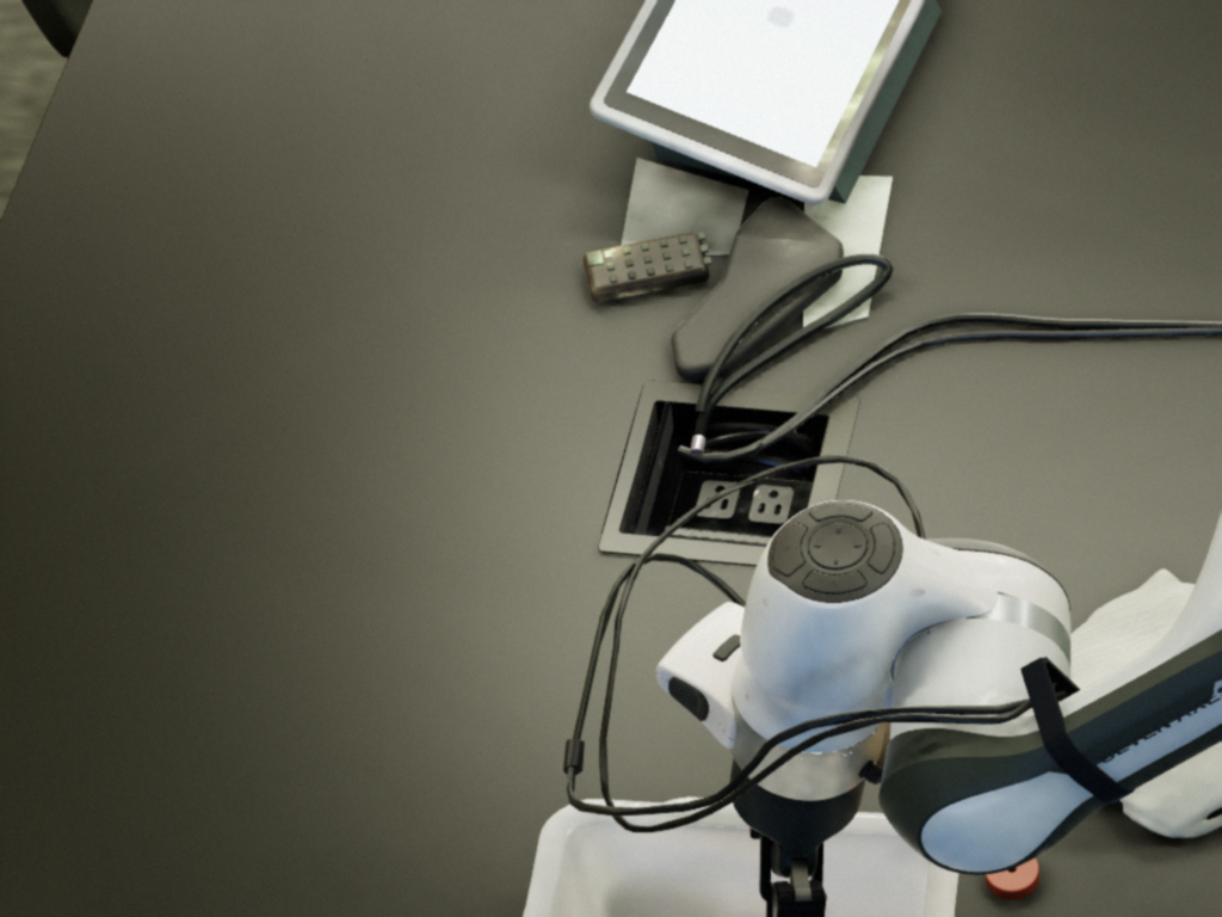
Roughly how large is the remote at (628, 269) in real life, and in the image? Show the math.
Physical size ≈ 8.8 cm
Edges: (587, 278), (705, 255)
Apparent size = √((705 − 587)² + (278 − 255)²) = 120 px
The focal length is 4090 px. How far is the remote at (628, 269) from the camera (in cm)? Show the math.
Distance from the camera = focal length × physical size ÷ apparent size = 4090 × 8.8 ÷ 120 = 299.9 cm
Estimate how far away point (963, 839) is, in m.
2.139
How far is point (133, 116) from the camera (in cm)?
317.5
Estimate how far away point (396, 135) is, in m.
3.126
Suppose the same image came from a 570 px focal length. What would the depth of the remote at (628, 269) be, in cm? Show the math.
Distance from the camera = focal length × physical size ÷ apparent size = 570 × 8.8 ÷ 120 = 41.8 cm
